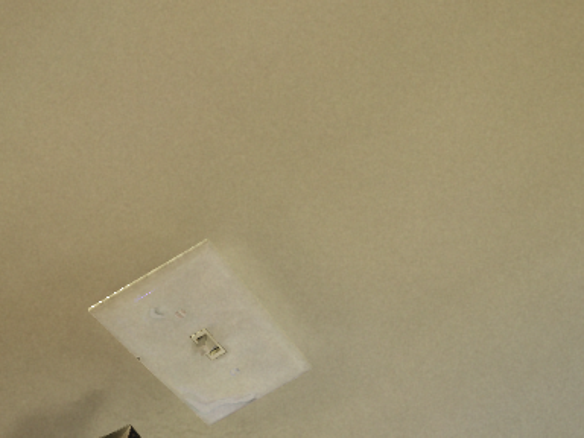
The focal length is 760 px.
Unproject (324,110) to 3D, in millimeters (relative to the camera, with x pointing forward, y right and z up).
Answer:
(394, 17, 56)

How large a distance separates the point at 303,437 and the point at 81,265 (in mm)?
213

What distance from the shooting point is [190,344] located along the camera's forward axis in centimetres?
45.7

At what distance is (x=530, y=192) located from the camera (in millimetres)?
453

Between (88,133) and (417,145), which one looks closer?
(88,133)

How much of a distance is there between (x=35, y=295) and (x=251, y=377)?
0.143 m

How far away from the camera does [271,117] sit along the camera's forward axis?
0.390 meters

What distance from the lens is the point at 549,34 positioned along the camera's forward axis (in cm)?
39.6

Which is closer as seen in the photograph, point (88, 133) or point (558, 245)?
point (88, 133)

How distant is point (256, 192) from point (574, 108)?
0.184m

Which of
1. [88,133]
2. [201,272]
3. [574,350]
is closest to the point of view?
[88,133]

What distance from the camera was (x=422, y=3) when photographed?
0.372 m

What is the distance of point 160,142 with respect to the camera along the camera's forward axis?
385 millimetres

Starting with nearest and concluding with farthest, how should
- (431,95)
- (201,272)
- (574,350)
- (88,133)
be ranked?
(88,133)
(431,95)
(201,272)
(574,350)

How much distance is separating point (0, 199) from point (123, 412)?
17.1cm

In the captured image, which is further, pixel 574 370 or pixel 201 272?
pixel 574 370

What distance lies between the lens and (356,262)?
0.456 meters

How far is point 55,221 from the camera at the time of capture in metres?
0.398

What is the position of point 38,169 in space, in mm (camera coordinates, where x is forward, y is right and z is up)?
(380, -125, 24)

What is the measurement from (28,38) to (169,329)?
185 mm

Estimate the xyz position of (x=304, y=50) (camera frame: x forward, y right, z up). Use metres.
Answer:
(0.373, 0.006, 0.082)

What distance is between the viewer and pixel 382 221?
44.2cm

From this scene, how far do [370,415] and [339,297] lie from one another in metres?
0.117
